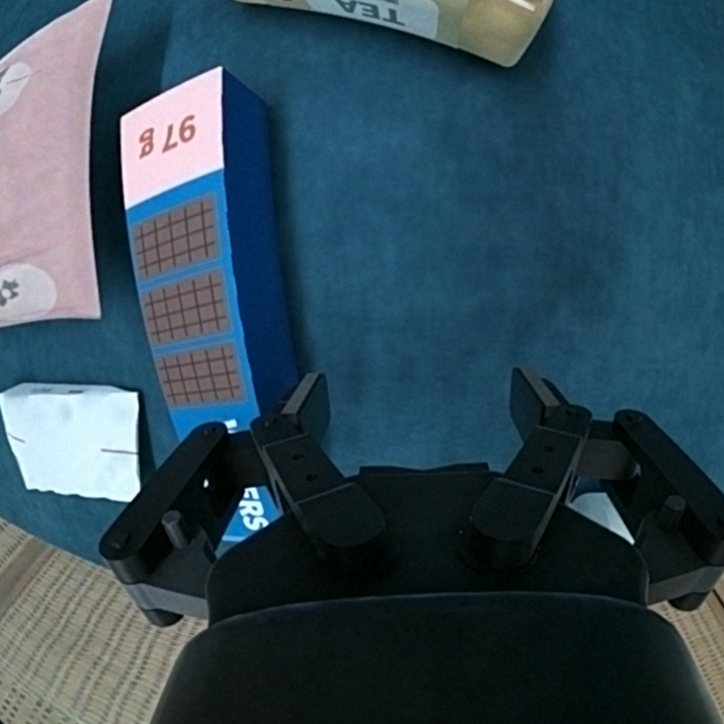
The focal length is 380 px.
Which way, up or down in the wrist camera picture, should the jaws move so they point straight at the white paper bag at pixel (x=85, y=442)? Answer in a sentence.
In image space, the end effector points at the white paper bag at pixel (x=85, y=442) after moving down.
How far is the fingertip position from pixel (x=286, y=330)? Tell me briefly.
The distance from the fingertips to pixel (x=286, y=330) is 7.5 cm.
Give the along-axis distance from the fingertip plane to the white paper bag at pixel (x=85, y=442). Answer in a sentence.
Along the gripper's pointing direction, the white paper bag at pixel (x=85, y=442) lies ahead of the fingertips by 2.0 cm.
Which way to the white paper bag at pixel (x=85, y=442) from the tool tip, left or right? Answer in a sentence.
Relative to the gripper, the white paper bag at pixel (x=85, y=442) is on the left.
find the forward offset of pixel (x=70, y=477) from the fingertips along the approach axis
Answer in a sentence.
Only counting the approach direction, pixel (x=70, y=477) is forward of the fingertip plane by 1.1 cm.
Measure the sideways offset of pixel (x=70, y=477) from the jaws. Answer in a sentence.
The off-center distance of pixel (x=70, y=477) from the gripper centerline is 25.6 cm left.
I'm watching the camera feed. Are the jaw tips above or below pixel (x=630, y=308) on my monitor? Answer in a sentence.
In the photo, the jaw tips are below pixel (x=630, y=308).
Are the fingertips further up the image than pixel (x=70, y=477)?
Yes.
